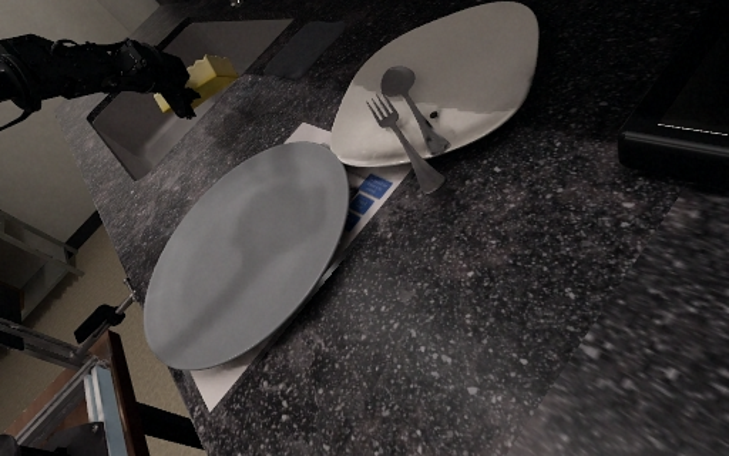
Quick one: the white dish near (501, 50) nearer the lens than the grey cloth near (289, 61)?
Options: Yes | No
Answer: Yes
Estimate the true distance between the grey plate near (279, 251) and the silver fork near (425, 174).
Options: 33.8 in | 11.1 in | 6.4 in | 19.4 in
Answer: 6.4 in
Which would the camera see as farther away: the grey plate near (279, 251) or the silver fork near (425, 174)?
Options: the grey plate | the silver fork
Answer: the grey plate
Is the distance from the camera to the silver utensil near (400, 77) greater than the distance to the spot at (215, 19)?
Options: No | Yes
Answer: No
